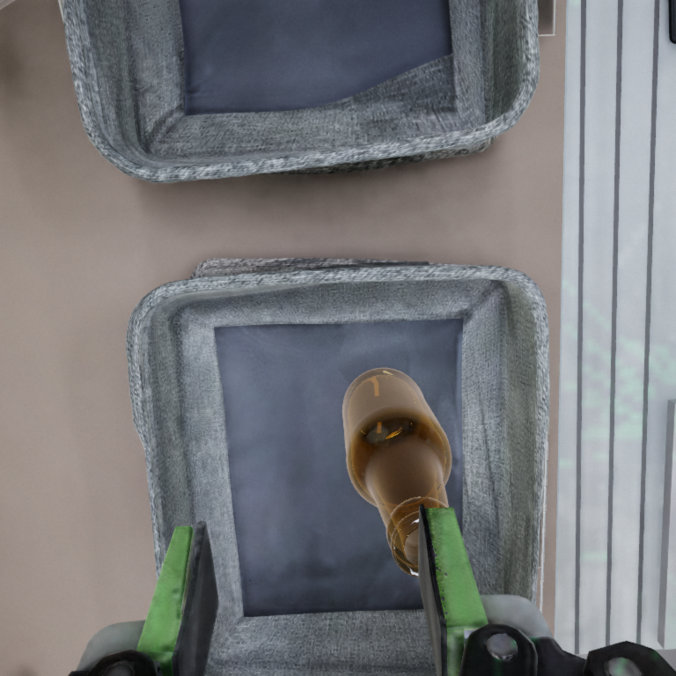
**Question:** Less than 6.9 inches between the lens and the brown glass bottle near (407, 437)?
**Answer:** no

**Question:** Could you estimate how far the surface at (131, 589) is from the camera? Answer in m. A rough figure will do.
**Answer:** 0.45 meters

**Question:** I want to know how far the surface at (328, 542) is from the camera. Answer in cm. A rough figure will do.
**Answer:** 45 centimeters

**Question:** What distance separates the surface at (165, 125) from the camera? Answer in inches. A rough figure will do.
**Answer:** 15 inches

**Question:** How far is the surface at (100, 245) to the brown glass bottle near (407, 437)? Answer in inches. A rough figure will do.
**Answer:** 9 inches

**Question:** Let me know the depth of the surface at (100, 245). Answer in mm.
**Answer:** 412 millimeters

